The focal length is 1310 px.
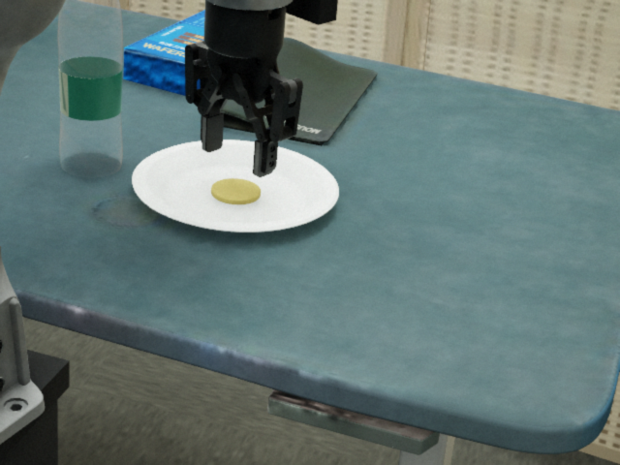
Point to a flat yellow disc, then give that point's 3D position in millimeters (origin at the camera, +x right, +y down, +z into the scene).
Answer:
(228, 195), at (-80, -36, 1277)

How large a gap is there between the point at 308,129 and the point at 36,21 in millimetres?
718

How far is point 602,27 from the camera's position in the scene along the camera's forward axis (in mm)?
1830

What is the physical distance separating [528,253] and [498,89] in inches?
16.93

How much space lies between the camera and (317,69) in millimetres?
1600

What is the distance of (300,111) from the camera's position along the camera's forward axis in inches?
58.56

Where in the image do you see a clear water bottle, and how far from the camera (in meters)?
(81, 109), 1.273 meters

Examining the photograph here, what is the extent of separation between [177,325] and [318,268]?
16.3cm

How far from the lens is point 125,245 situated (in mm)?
1188

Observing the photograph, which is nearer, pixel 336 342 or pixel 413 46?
pixel 336 342

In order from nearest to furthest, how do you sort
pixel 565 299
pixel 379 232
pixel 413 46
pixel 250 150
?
pixel 565 299 → pixel 379 232 → pixel 250 150 → pixel 413 46

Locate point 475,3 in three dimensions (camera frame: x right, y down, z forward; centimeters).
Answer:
(23.8, -33.0, 188.6)

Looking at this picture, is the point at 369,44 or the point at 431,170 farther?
the point at 369,44

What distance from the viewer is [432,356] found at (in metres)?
1.068

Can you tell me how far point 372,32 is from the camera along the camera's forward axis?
1.967 meters

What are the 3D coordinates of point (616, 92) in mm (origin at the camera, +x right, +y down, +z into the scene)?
(435, -198, 1858)

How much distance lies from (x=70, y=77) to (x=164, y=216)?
6.44 inches

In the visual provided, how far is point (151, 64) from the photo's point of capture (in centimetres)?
151.9

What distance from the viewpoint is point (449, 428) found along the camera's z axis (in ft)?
3.328
